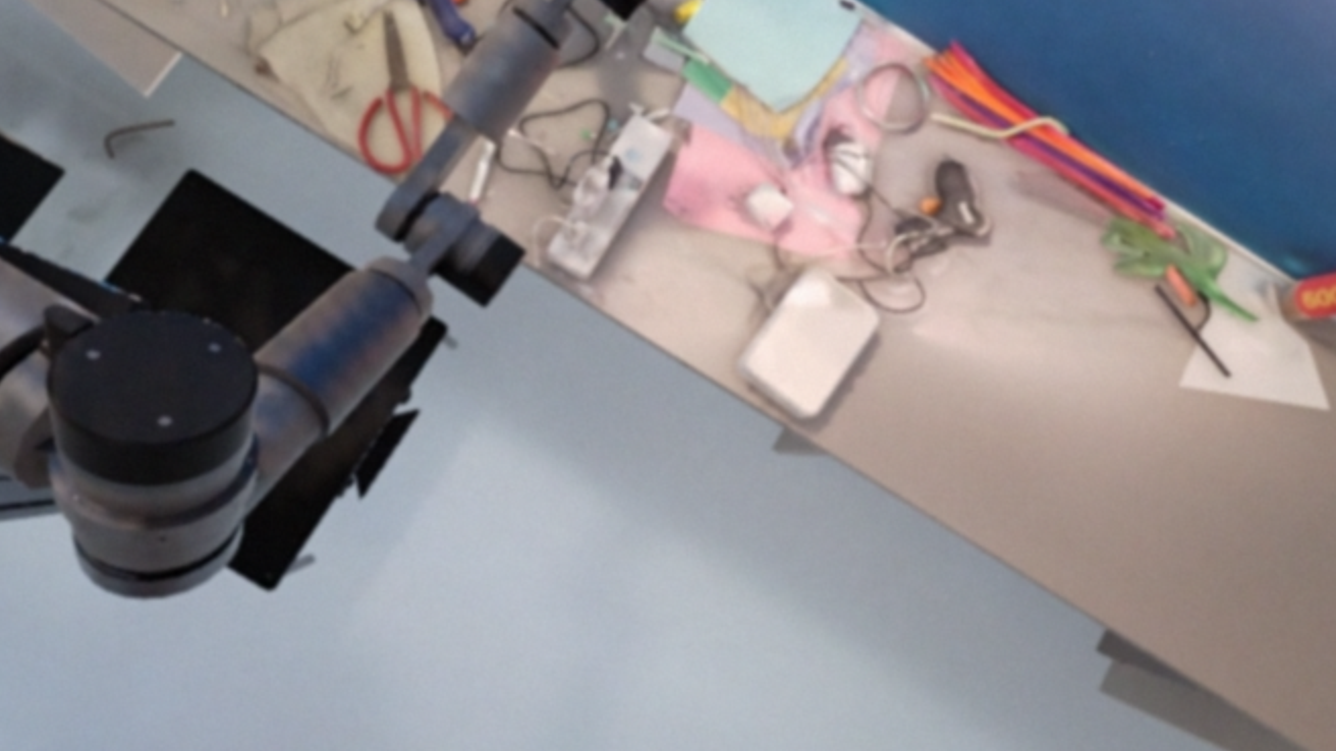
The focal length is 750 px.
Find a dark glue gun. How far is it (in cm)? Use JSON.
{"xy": [952, 182], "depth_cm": 90.6}
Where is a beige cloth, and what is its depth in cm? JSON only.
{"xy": [277, 37], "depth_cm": 85.6}
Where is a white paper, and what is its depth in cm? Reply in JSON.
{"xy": [1279, 355], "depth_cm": 94.6}
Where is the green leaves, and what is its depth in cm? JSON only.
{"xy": [1198, 265], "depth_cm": 93.6}
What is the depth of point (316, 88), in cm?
85.7
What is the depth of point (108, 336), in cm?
31.4
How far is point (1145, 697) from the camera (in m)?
1.50
